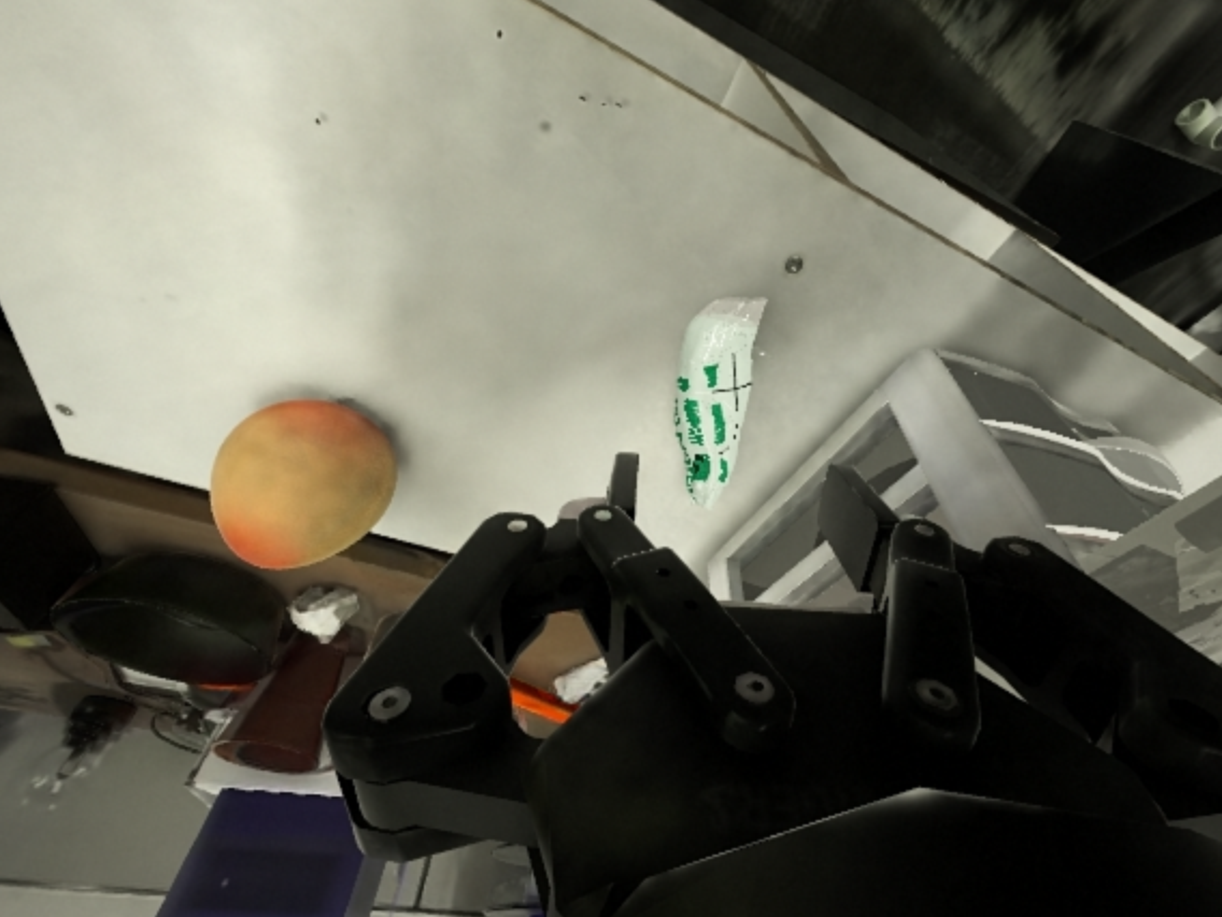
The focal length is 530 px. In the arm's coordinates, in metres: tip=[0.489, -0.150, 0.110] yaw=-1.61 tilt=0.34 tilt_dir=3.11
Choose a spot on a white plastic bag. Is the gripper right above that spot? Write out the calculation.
White plastic bag: at (711, 403)
Spot straight below the gripper: (712, 358)
Error right in the image ≈ 0.003 m
Error up in the image ≈ -0.024 m
Image right, in the arm's axes = (cos(yaw), sin(yaw)) = (cos(-1.61), sin(-1.61)) = (-0.039, -0.999)
Image up, in the arm's axes = (-sin(yaw), cos(yaw)) = (0.999, -0.039)
Move = error right * image right + error up * image up = 0.003 * (-0.039, -0.999) + (-0.024) * (0.999, -0.039) = (-0.024, -0.002) m
Goal = tip + move = (0.489, -0.150) + (-0.024, -0.002) = (0.465, -0.152) m
Length of the move = sqrt((-0.024)^2 + (-0.002)^2) = 0.024 m
Lined up (within 0.02 m)? 0.024 >= 0.02, so no
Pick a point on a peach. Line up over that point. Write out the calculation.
Peach: at (287, 453)
Spot straight below the gripper: (712, 358)
Error right in the image ≈ -0.181 m
Error up in the image ≈ -0.045 m
Image right, in the arm's axes = (cos(yaw), sin(yaw)) = (cos(-1.61), sin(-1.61)) = (-0.039, -0.999)
Image up, in the arm's axes = (-sin(yaw), cos(yaw)) = (0.999, -0.039)
Move = error right * image right + error up * image up = -0.181 * (-0.039, -0.999) + (-0.045) * (0.999, -0.039) = (-0.038, 0.183) m
Goal = tip + move = (0.489, -0.150) + (-0.038, 0.183) = (0.451, 0.033) m
Length of the move = sqrt((-0.038)^2 + 0.183^2) = 0.187 m
Already lined up (within 0.02 m)? 0.187 >= 0.02, so no
